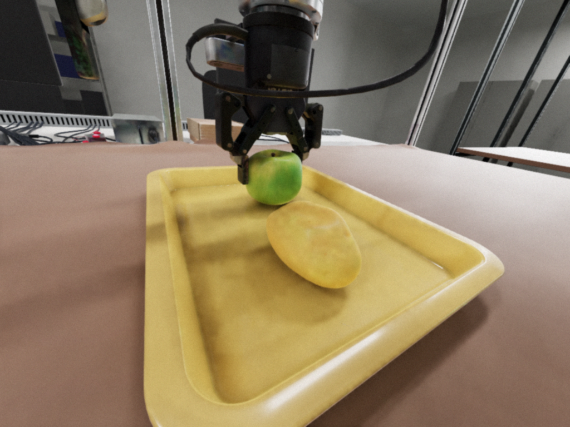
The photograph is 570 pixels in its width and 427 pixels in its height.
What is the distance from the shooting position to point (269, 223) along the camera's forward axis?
0.600 feet

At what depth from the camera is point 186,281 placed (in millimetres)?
152

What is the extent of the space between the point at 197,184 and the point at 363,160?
1.838 feet

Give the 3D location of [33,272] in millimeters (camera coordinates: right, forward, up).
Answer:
(-188, 159, -44)

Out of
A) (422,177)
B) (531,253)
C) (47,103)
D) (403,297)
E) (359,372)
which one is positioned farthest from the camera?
(47,103)

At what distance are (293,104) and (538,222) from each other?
449mm

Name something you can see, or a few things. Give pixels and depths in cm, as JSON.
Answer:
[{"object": "yellow potato", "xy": [337, 263], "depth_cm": 14.0}, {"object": "green apple", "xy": [265, 178], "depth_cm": 26.0}]

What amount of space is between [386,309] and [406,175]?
1.659ft

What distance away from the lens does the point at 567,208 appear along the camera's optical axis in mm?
445

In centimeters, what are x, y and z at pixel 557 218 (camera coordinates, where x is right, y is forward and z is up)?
(49.2, 38.3, -0.9)

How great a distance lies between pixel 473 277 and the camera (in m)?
0.153

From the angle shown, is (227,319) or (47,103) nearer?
(227,319)

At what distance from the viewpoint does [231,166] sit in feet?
1.170

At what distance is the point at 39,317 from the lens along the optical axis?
12.9 centimetres

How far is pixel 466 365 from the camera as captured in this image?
5.07 inches

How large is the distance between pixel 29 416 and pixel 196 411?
0.273 feet

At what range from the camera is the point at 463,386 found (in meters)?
0.118

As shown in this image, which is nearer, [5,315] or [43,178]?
[5,315]
